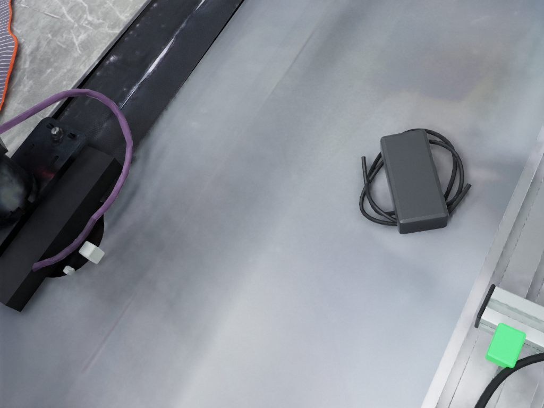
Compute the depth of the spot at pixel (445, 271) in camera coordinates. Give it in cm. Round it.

46 centimeters

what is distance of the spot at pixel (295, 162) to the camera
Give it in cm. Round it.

54 centimeters

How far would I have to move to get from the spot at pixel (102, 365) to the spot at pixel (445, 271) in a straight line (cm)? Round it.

32 centimeters

